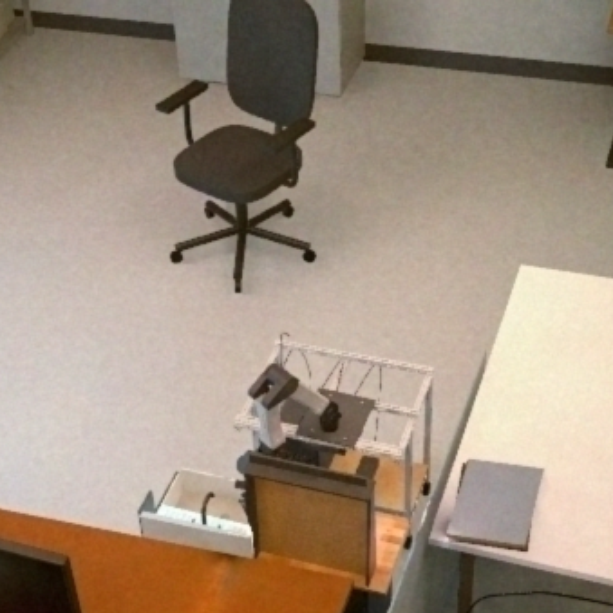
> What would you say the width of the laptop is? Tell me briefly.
Best guess: 0.21 m.
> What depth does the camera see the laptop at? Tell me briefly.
About 3.71 m from the camera.
